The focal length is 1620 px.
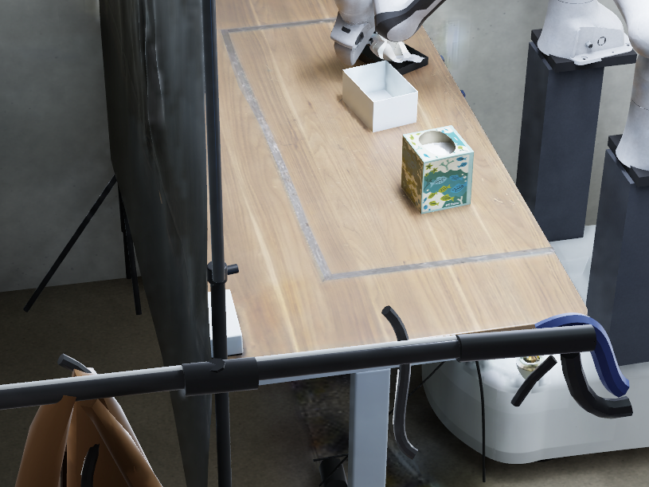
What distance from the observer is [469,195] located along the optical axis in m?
3.335

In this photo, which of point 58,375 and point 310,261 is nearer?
point 310,261

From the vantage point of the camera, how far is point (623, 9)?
325.4 centimetres

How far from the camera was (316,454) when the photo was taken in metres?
4.003

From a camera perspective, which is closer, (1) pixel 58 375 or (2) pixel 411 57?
(2) pixel 411 57

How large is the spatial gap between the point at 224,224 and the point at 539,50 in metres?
1.033

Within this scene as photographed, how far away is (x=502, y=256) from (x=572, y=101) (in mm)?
813

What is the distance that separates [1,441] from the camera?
4.024 metres

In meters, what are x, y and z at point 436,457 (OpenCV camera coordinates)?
(0.277, 0.529, 4.001)

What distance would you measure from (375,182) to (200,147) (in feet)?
2.761

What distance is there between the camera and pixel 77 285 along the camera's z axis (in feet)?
14.942

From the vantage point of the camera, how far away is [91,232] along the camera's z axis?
447.8cm

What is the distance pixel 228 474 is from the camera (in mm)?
2947

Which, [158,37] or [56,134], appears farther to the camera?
[56,134]

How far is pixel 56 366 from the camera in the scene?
426.4cm

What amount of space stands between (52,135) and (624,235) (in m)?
1.600

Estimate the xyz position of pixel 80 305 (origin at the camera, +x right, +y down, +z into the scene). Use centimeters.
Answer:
(-67.7, 17.2, 447.9)
